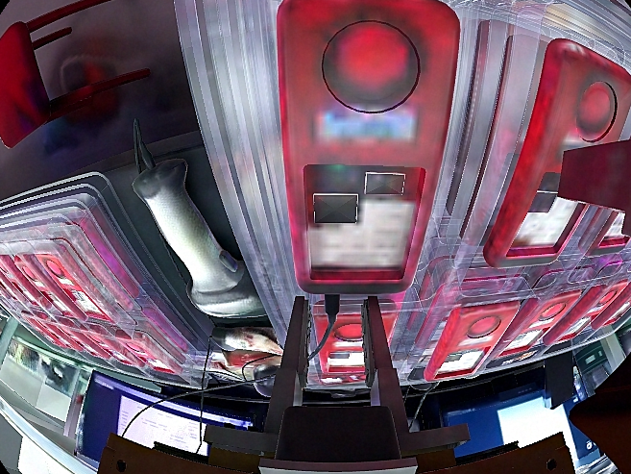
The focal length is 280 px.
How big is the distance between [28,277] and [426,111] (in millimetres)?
388

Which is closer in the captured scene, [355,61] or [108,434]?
[355,61]

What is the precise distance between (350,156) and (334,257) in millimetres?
44

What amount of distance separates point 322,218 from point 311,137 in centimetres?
3.1

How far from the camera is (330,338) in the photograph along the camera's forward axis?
0.566 feet

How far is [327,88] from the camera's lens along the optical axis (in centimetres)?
6.7

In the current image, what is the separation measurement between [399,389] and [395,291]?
43 millimetres

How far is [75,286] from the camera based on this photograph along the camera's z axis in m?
0.19

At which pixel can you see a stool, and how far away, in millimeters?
(84, 95), 497 millimeters

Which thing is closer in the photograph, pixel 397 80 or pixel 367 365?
pixel 397 80

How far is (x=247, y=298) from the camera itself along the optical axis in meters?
0.22

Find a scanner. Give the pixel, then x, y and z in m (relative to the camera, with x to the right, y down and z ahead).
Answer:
[223,283], at (-0.075, 0.037, 0.214)

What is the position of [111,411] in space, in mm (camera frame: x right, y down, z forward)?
(-455, 375, 409)

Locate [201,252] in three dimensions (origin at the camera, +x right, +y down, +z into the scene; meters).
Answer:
(-0.087, 0.012, 0.200)

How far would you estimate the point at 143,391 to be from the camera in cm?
45.2

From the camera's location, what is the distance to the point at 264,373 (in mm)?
393

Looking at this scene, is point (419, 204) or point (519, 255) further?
point (519, 255)

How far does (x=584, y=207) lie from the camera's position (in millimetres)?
86

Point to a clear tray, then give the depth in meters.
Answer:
(129,322), 0.215 meters

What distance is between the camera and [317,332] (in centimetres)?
16.8
